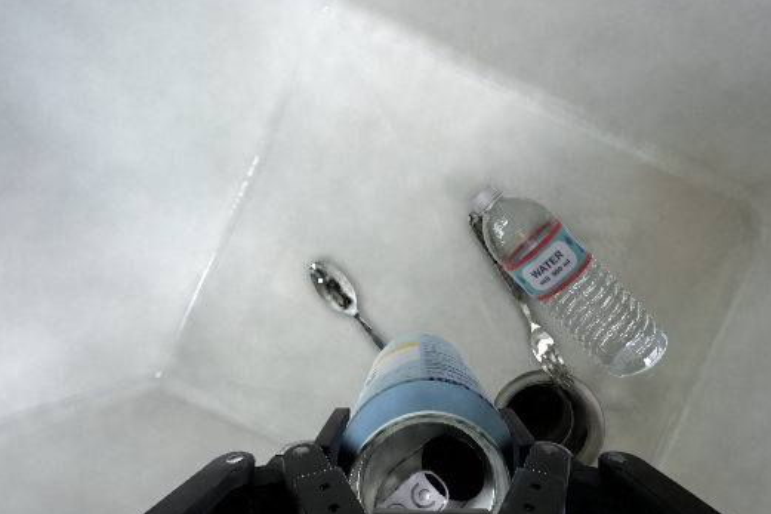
Query: Is the metal utensil near (332, 294) inside 8 cm of the manipulator's finger tips? Reply YES or NO.
Result: NO.
Query: my fingertips and the plastic bottle near (570, 264): how far apart in centimeters? Digits only.
Result: 18
Query: What's the left-right and up-down distance between where the gripper is pointing and the fork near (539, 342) in centimeters? Digits only. Use signs: + is right and down.
Result: 11, -1
